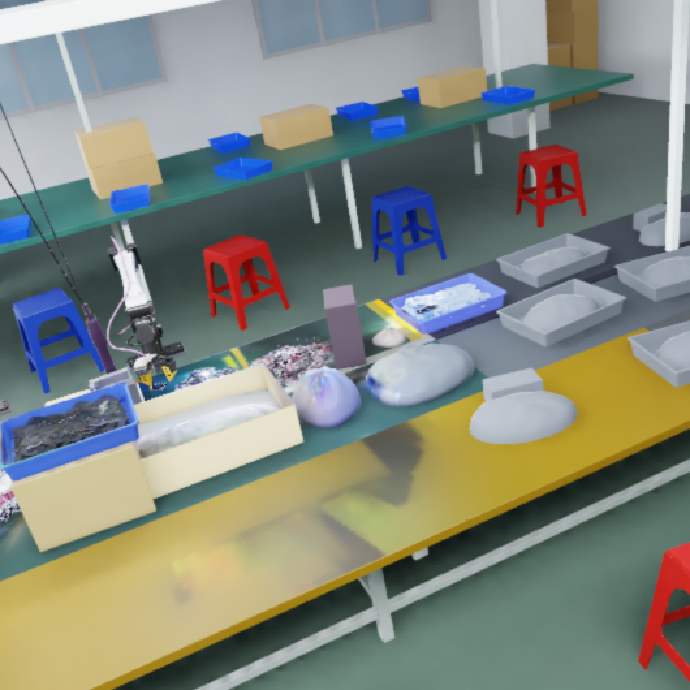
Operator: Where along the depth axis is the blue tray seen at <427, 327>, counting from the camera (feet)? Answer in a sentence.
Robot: The estimated depth of the blue tray seen at <427, 327> from the camera is 8.7 feet.
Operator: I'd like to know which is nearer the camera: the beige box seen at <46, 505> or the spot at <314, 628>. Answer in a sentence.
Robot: From the camera's viewpoint, the closer of the beige box seen at <46, 505> and the spot at <314, 628> is the beige box seen at <46, 505>.
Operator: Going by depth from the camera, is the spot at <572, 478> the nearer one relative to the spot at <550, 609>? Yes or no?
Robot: yes
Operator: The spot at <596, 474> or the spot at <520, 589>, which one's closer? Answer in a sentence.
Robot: Between the spot at <520, 589> and the spot at <596, 474>, the one that comes first in depth is the spot at <520, 589>.
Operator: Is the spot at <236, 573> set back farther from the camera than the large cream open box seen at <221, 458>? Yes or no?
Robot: no
